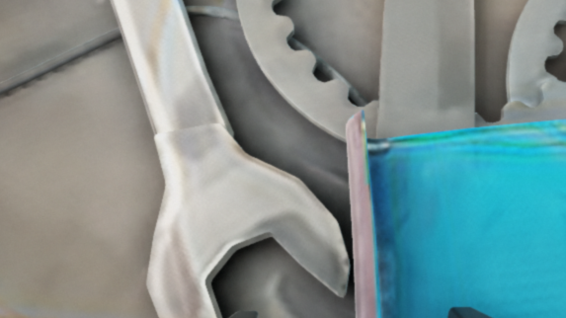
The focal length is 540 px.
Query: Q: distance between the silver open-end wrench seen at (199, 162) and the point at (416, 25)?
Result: Somewhere around 2.8 inches.
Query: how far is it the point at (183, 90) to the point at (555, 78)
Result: Best guess: 4.0 inches.
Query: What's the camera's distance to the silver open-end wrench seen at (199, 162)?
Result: Estimated at 5.5 inches.
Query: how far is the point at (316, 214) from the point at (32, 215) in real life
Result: That's roughly 3.0 inches.
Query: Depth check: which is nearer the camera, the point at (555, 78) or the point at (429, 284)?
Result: The point at (429, 284) is nearer the lens.
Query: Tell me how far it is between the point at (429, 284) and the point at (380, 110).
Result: Approximately 1.8 inches.
